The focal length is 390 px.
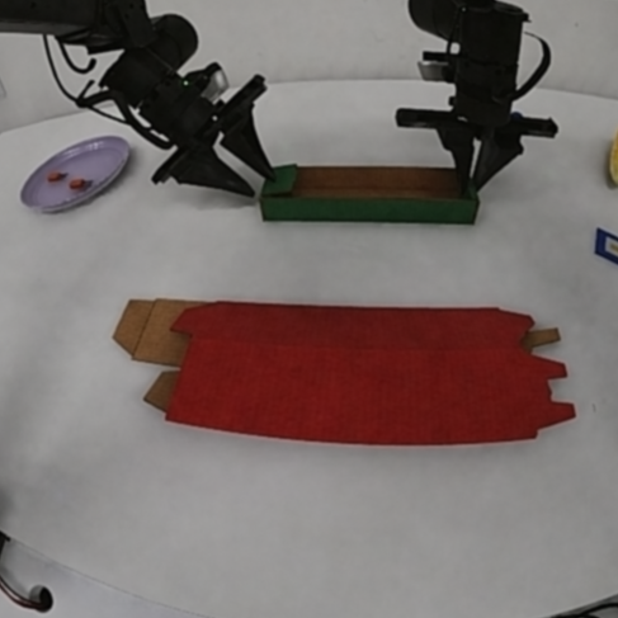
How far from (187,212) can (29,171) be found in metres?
0.413

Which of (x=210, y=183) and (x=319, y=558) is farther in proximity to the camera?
(x=210, y=183)

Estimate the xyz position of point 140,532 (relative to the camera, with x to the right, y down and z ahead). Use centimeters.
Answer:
(-11.0, 16.4, 22.6)

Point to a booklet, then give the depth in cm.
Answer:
[611,244], 34.6 cm

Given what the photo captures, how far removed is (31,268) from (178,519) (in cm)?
35.8

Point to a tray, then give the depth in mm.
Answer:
[405,202], 367 mm

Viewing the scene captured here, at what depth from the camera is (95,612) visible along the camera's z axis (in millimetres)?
200

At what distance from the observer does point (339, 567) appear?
8.38 inches

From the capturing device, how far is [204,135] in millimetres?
332

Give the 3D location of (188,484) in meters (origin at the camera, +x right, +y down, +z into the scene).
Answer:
(-0.080, 0.128, 0.249)

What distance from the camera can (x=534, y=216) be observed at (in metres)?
0.385

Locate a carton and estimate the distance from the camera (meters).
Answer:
[283, 394], 0.257 meters

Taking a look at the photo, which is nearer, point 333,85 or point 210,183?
point 210,183

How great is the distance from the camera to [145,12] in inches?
9.57

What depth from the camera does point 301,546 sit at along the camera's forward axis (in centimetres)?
22.3

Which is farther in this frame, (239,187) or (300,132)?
(300,132)

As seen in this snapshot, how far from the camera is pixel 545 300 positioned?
0.320 m

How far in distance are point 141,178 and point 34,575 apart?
0.500 metres

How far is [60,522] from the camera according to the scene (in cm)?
22.3

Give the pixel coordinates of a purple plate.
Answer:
(93, 163)

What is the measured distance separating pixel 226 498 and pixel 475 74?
1.236 feet
